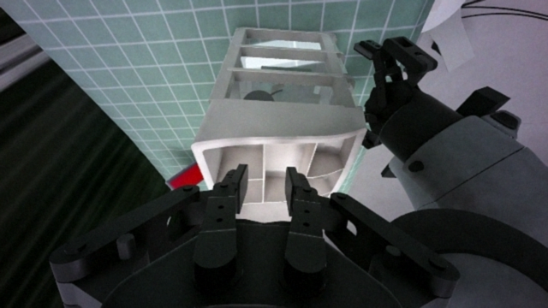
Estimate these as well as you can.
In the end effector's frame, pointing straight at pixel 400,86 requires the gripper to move up.
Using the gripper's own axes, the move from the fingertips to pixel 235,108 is 1 inch left, 2 inches up and 2 inches forward.
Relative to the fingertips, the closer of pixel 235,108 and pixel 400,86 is pixel 235,108.
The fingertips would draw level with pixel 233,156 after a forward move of 3 inches.
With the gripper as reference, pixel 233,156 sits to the left.
